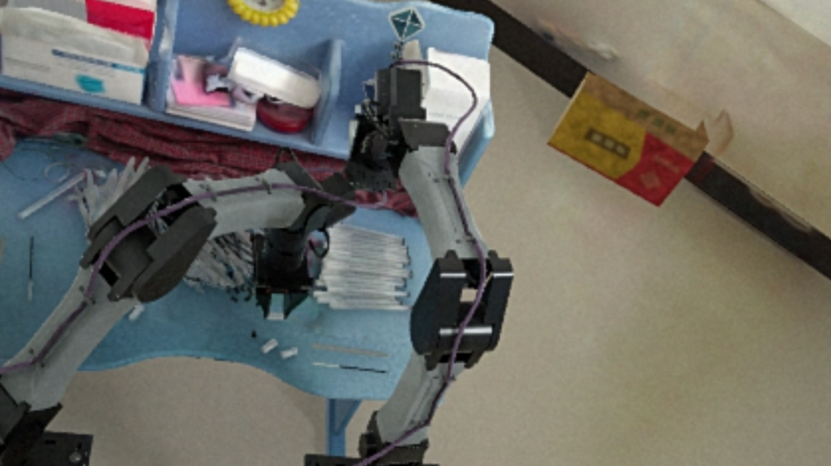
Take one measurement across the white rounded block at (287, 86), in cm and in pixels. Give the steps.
True size ≈ 13.9 cm
Endpoints: (232, 63), (319, 100)
Size in pixels = √((319 - 232)² + (100 - 63)²) = 95 px
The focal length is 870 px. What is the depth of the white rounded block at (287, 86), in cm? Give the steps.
Depth = focal length × true size / size in pixels = 870 × 13.9 / 95 = 127.3 cm
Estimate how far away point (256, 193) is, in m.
1.044
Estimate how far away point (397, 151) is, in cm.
108.3
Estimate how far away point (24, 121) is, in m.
1.335
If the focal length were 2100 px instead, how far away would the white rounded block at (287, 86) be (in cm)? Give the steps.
Depth = focal length × true size / size in pixels = 2100 × 13.9 / 95 = 307.3 cm
